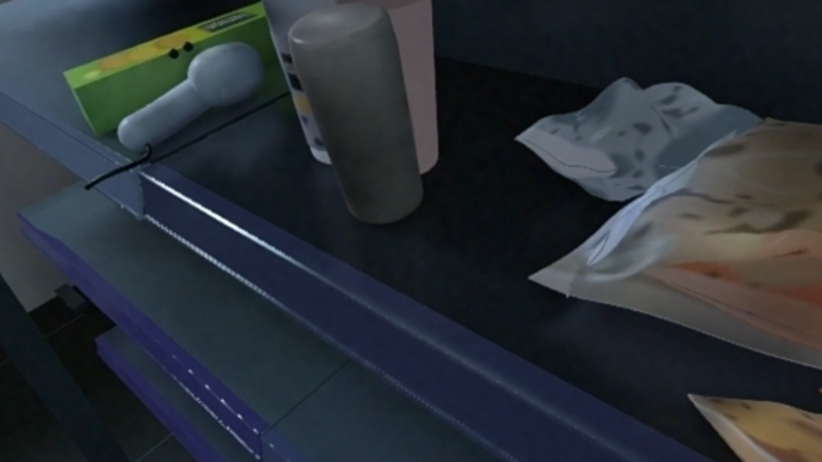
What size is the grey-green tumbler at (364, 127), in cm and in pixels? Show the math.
Real size ≈ 13.9 cm
Edges: (333, 5), (388, 222)
Size in the image = √((388 - 333)² + (222 - 5)²) = 224 px
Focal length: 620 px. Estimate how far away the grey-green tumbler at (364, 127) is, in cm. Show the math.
Distance from the camera = focal length · real size / size in the image = 620 · 13.9 / 224 = 38.5 cm
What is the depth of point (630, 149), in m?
0.357
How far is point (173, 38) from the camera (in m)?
0.652
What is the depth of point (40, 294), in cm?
183.1
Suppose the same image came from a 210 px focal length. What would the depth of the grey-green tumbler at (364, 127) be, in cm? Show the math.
Distance from the camera = focal length · real size / size in the image = 210 · 13.9 / 224 = 13.0 cm
